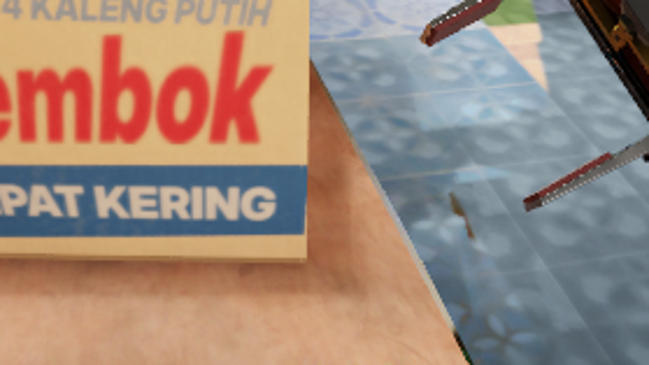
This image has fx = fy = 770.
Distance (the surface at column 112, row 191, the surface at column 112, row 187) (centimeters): 0.3
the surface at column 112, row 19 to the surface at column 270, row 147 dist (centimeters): 11.1
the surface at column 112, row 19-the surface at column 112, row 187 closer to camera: surface at column 112, row 19
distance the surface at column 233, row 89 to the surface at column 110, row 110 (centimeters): 6.8
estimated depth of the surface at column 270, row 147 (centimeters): 43.2
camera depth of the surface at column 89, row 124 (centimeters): 41.4
